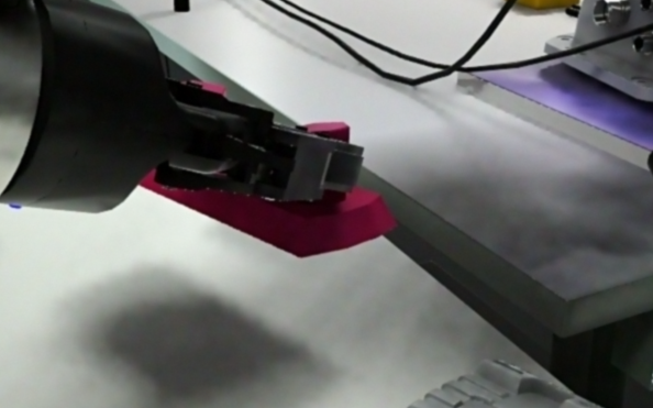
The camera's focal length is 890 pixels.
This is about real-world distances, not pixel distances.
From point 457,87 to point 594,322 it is 35.4 cm.
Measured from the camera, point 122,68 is 29.1 cm away.
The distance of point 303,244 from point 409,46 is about 54.1 cm.
